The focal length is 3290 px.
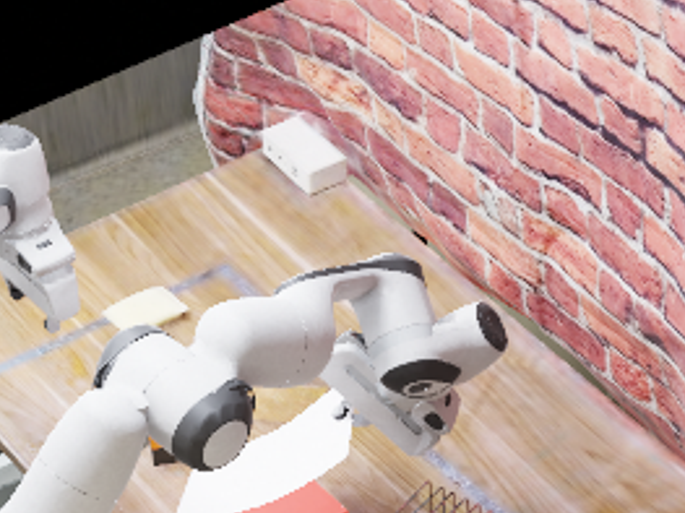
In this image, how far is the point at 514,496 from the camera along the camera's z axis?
14.862ft

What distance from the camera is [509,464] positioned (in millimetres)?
4580

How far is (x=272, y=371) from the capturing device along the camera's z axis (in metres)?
3.936

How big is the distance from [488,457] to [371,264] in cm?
53.4

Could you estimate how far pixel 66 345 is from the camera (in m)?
4.838

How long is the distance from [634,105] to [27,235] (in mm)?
812

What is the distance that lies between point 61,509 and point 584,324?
3.541 ft

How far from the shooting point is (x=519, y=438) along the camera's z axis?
4.620 meters

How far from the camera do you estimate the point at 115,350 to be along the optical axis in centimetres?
392.4

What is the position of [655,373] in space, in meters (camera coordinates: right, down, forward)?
(0.429, 0.161, 4.541)

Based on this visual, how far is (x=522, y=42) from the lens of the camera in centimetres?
451.2

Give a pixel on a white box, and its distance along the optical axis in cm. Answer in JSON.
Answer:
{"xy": [308, 162], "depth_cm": 506.9}

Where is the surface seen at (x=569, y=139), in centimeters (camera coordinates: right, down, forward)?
(30.9, -16.0, 450.6)

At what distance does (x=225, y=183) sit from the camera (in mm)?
5119

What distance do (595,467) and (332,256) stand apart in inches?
24.13
